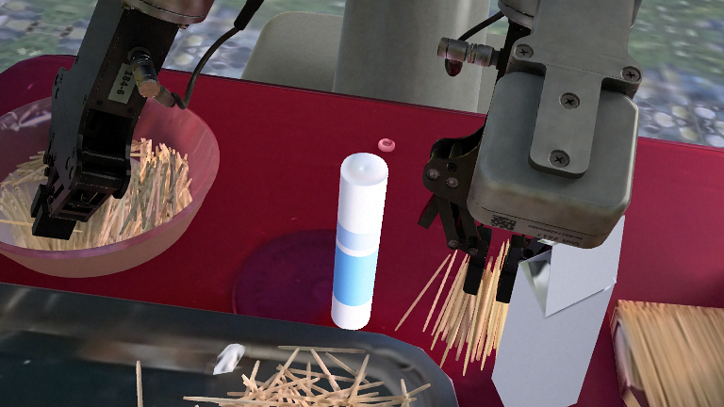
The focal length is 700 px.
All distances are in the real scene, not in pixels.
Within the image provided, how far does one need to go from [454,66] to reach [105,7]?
0.535 ft

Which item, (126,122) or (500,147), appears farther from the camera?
(126,122)

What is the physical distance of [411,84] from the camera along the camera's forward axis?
75.7cm

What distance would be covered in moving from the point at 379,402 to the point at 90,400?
136 mm

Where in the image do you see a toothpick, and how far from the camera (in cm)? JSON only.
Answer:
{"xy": [326, 401], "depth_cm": 32.3}

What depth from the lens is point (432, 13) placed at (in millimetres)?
754

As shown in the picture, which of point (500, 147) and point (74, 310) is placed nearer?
point (500, 147)

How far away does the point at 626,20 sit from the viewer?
0.21m

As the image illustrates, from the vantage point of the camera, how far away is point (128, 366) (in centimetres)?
34.0

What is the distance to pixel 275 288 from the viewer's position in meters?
0.38

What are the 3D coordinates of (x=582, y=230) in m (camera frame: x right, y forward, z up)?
(0.061, 0.194, -0.007)

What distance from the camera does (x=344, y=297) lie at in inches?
13.77

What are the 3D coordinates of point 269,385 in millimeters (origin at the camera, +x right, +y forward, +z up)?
(-44, 333, -87)

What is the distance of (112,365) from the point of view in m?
0.34

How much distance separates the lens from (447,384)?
335 millimetres

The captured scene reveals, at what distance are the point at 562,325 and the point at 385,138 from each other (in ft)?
0.76

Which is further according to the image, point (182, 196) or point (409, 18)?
point (409, 18)

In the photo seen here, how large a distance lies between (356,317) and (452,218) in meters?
0.07
